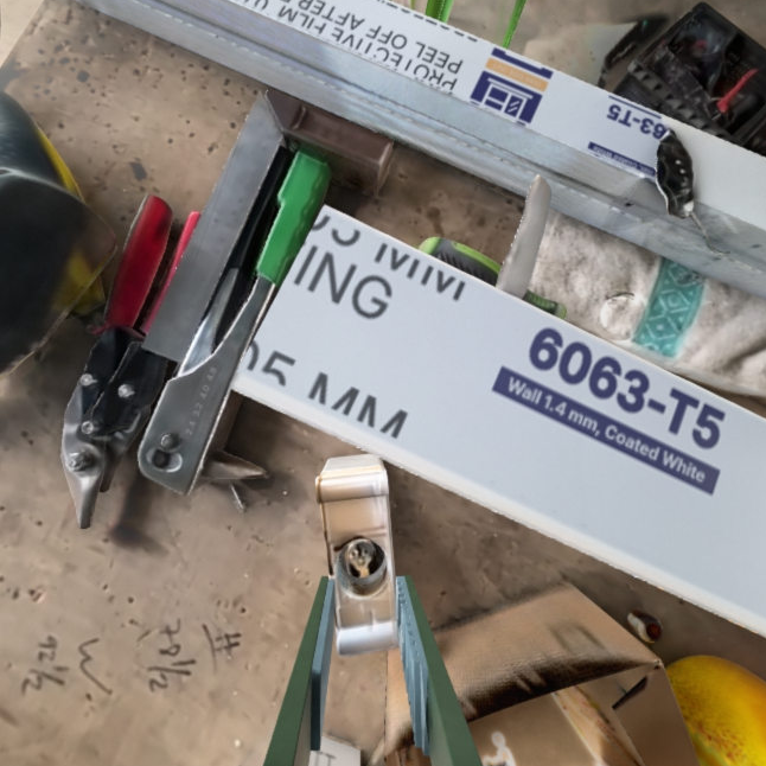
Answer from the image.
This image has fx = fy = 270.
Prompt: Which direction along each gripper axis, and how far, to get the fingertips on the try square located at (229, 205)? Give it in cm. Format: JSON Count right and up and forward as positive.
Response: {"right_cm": -9.5, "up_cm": 23.4, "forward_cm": 3.6}

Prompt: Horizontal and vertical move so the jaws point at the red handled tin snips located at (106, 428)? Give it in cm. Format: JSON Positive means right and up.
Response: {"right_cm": -17.4, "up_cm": 7.9}

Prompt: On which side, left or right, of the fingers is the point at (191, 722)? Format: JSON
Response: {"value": "left"}

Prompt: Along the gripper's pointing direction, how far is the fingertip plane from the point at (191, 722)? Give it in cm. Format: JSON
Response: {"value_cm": 7.1}

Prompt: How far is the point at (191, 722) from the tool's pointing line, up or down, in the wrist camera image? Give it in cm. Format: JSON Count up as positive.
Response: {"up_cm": -12.2}

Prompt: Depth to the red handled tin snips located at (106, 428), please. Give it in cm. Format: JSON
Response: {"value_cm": 18.2}

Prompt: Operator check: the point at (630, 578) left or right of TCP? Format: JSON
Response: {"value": "right"}

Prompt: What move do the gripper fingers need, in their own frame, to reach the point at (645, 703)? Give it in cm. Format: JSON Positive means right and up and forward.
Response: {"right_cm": 13.8, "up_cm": -5.3, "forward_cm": 1.1}

